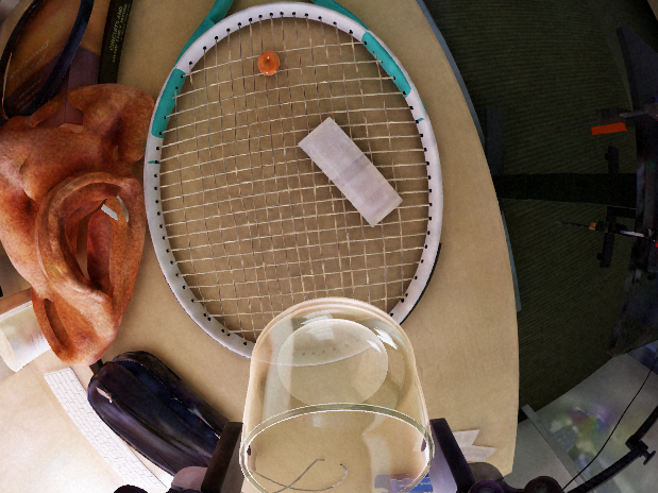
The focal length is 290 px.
Query: Roughly how much farther back than the glass located at column 368, row 395 is the white keyboard located at column 72, row 398? Use a full sentence.
Result: The front-to-back separation from the glass located at column 368, row 395 back to the white keyboard located at column 72, row 398 is 20.2 centimeters.
Query: Between the spot at column 203, row 421 and the tennis racket located at column 386, row 57, which is further from where the shot was taken? Use a full sentence.
Result: Of the tennis racket located at column 386, row 57 and the spot at column 203, row 421, the camera is farther from the spot at column 203, row 421.
Query: What's the range from the camera to the spot at column 341, row 142? Use a full sentence.
Result: The spot at column 341, row 142 has a depth from the camera of 22.8 centimeters.
Query: which is deeper the spot at column 58, row 108 or the dark pouch located at column 145, row 417
Use a full sentence.
Result: Given the spot at column 58, row 108 and the dark pouch located at column 145, row 417, the farther one from the lens is the dark pouch located at column 145, row 417.
Query: What's the distance between the dark pouch located at column 145, row 417 and the glass located at column 368, row 395? Use a full sentence.
Result: The straight-line distance between the dark pouch located at column 145, row 417 and the glass located at column 368, row 395 is 32.5 centimeters.
Query: Pick the nearer of the spot at column 491, row 17 and the spot at column 429, row 84. Use a full sentence.
Result: The nearer to the camera, of the spot at column 491, row 17 and the spot at column 429, row 84, is the spot at column 429, row 84.
